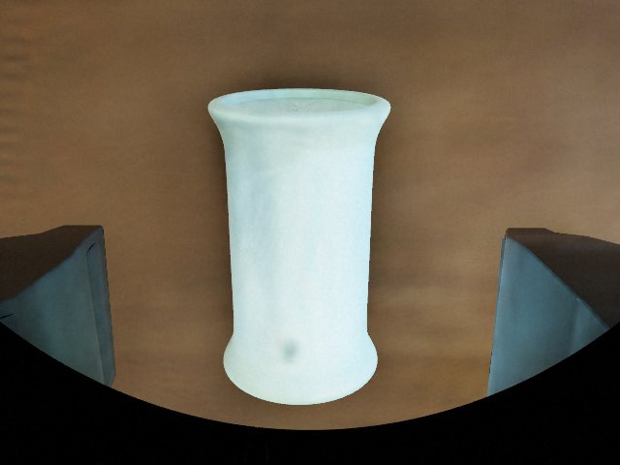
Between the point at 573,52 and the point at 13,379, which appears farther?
the point at 573,52

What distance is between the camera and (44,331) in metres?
0.061

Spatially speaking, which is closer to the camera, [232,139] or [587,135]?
[232,139]

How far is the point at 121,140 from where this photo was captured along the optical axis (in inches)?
4.63

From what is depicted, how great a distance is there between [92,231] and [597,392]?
0.071 metres

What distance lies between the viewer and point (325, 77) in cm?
11.3

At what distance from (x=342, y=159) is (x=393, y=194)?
0.103ft

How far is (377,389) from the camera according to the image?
137 millimetres

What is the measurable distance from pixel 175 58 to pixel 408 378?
3.29 inches

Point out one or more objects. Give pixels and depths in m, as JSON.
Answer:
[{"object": "white spool", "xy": [302, 321], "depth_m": 0.100}]

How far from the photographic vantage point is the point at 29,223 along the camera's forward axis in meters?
0.124

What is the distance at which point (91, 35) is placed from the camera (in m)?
0.111

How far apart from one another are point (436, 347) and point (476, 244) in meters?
0.025

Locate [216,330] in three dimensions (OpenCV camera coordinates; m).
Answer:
(-0.020, 0.021, 0.132)

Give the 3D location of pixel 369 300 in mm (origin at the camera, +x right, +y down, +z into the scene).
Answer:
(13, 15, 130)

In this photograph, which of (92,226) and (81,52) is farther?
(81,52)

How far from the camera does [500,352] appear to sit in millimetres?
76

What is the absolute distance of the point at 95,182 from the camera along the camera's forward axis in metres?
0.121
